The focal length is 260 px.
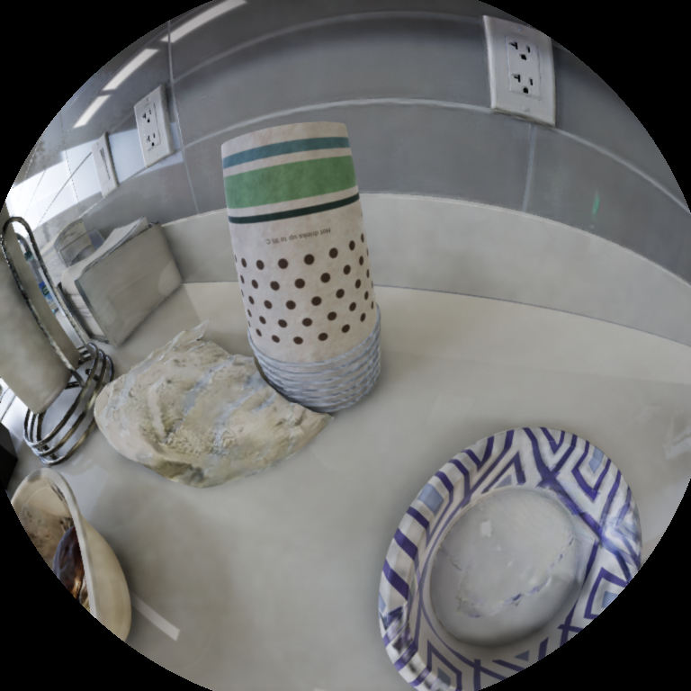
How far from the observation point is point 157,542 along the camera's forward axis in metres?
0.096

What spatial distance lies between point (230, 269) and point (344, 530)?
325 millimetres

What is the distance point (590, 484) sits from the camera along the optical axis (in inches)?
3.18

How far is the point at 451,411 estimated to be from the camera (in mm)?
161

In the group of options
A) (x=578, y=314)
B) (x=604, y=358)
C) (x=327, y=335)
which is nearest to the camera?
(x=327, y=335)

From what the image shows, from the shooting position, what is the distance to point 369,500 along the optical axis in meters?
0.124

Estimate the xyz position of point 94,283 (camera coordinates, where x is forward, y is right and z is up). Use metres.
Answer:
(0.193, -0.301, 0.074)

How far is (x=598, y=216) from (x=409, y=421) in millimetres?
308

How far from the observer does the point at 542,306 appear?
239 mm

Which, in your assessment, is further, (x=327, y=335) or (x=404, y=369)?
(x=404, y=369)

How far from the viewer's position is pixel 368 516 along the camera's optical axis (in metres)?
0.117

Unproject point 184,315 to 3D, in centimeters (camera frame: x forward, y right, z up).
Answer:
(27.7, -20.3, 3.8)

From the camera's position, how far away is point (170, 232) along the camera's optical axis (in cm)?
28.6

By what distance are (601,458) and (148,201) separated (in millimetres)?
571

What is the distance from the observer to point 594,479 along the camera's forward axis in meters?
0.080

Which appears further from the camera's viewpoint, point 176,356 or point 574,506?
point 176,356

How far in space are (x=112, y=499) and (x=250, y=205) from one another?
0.224 m
